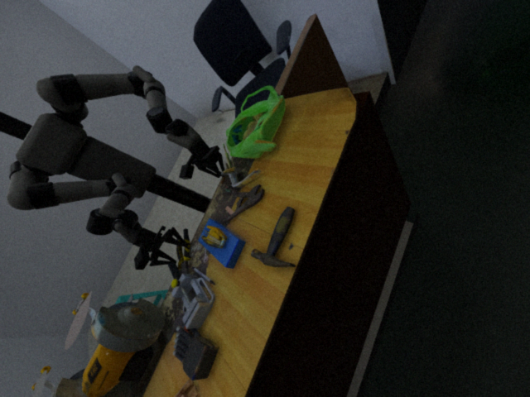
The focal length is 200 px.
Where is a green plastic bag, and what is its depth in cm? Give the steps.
Location: (233, 144)
Endpoints: (246, 157), (264, 86)
Apparent span = √((264 − 246)² + (157 − 86)²) = 73 px
Physical span ≈ 24.0 cm
Distance = focal length × physical span / apparent span = 200 × 24.0 / 73 = 65.8 cm
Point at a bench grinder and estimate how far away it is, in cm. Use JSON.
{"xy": [127, 348], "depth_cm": 49.7}
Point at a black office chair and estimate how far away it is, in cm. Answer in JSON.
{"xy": [225, 50], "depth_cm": 148.2}
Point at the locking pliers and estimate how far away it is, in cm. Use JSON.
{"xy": [254, 198], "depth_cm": 57.2}
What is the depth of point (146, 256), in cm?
56.1
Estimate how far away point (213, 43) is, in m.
1.445
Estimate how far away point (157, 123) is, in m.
0.606
